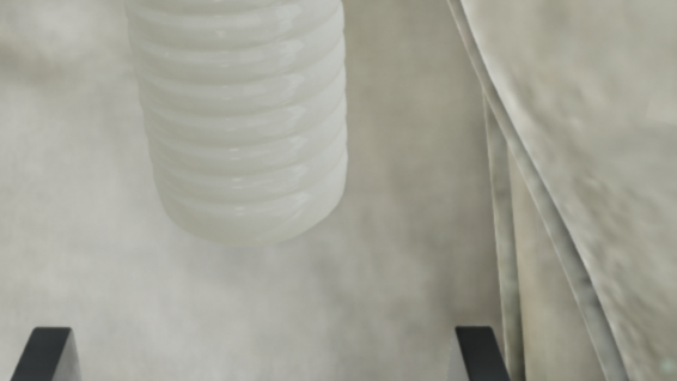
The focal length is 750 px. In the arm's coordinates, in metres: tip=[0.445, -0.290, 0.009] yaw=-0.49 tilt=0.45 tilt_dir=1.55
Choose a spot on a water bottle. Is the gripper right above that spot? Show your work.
Water bottle: at (269, 53)
Where the gripper would land: (332, 239)
Error right in the picture ~ -0.008 m
Error up in the picture ~ 0.057 m
Picture right, in the arm's axes = (cos(yaw), sin(yaw)) = (cos(-0.49), sin(-0.49)) = (0.882, -0.471)
Picture up, in the arm's axes = (-sin(yaw), cos(yaw)) = (0.471, 0.882)
Move = error right * picture right + error up * picture up = -0.008 * (0.882, -0.471) + 0.057 * (0.471, 0.882) = (0.020, 0.054) m
Goal = tip + move = (0.445, -0.290) + (0.020, 0.054) = (0.465, -0.236) m
Distance to move = sqrt(0.020**2 + 0.054**2) = 0.058 m
Lined up (within 0.02 m)? 0.058 >= 0.02, so no
